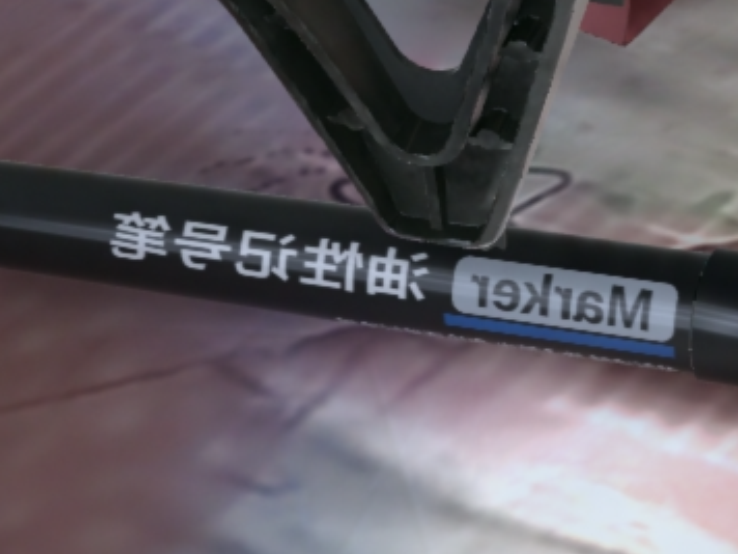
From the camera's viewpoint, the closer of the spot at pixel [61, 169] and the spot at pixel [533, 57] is the spot at pixel [533, 57].
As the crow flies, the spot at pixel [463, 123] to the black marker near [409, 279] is 5.1 cm.
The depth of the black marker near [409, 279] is 42.6 cm.
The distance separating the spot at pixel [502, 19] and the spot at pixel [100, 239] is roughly 9.1 cm.
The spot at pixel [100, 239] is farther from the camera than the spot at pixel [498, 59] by 6.3 cm.
